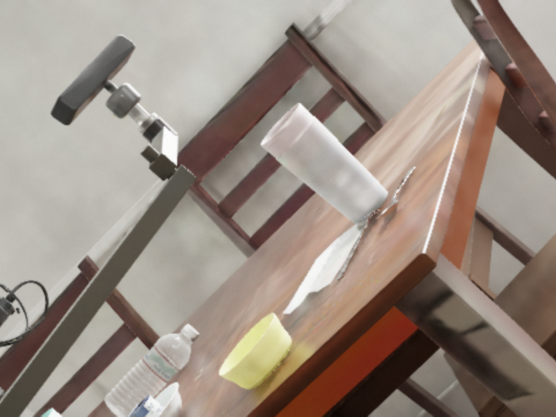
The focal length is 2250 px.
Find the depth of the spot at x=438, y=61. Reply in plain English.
4.57 m, roughly.

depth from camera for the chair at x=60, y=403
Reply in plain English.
I'd estimate 4.57 m.

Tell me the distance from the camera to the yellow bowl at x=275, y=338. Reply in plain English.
The depth is 3.22 m.

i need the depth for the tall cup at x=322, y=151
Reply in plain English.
I'd say 3.46 m.

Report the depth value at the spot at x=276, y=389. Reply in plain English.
Estimated at 3.13 m.

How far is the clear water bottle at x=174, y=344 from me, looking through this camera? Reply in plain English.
It's roughly 3.84 m from the lens.

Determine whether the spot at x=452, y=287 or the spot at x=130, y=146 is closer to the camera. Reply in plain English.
The closer one is the spot at x=452, y=287.

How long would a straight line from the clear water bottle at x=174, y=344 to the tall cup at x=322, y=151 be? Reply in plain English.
Somewhere around 0.56 m.

